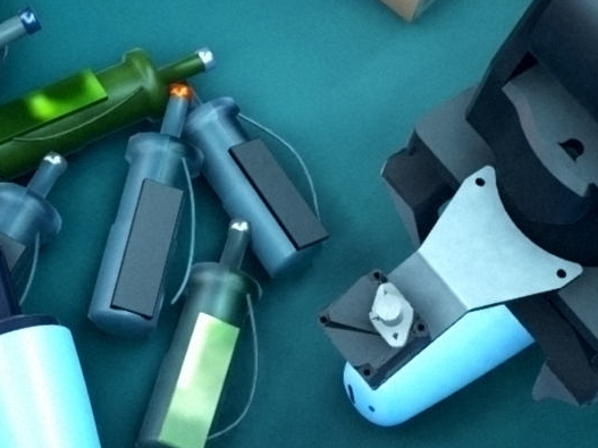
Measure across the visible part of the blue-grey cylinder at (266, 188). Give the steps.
Real span ≈ 7.4 cm
Edge pixels: (207, 102), (314, 258)
Span in the image = √((314 - 207)² + (258 - 102)²) = 189 px
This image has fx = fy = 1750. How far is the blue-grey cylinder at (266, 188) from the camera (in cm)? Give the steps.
Depth = focal length · real span / span in the image = 1750 · 7.4 / 189 = 68.5 cm
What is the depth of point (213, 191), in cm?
69.7
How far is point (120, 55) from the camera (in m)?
0.721
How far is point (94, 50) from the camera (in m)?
0.719
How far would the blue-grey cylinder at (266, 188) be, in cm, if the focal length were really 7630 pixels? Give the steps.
Depth = focal length · real span / span in the image = 7630 · 7.4 / 189 = 298.7 cm
